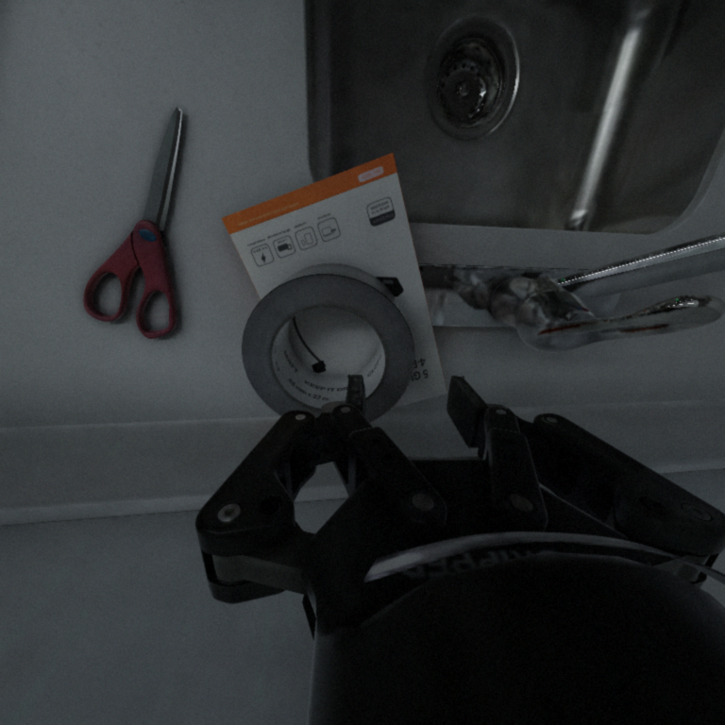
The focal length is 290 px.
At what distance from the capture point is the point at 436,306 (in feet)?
0.907

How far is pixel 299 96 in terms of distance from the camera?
0.708 feet

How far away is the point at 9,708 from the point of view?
13.3 centimetres

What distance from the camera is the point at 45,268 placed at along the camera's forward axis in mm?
238

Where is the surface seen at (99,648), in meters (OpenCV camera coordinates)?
(-0.138, 0.150, 0.153)

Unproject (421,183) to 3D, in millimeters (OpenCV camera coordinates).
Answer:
(77, -235, 383)

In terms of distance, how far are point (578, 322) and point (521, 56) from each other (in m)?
0.389

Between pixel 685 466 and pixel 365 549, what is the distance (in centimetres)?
39.1

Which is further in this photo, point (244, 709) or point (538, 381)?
point (538, 381)

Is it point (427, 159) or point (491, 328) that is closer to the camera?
point (491, 328)

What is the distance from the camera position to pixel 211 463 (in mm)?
257

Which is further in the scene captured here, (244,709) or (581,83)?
(581,83)

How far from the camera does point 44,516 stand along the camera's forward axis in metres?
0.214

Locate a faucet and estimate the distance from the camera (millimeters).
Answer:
(611, 282), 227 millimeters

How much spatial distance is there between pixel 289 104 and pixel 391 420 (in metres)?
0.293

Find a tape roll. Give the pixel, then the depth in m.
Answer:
(363, 299), 0.180 m

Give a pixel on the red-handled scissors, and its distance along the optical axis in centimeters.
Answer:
[129, 257], 23.5 centimeters

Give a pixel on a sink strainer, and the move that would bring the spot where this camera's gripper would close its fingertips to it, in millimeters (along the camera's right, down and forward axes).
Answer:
(475, 100), offset (122, -357, 206)

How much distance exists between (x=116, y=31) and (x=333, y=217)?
182mm

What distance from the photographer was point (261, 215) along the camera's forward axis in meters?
0.204

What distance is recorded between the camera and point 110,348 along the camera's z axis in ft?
0.887
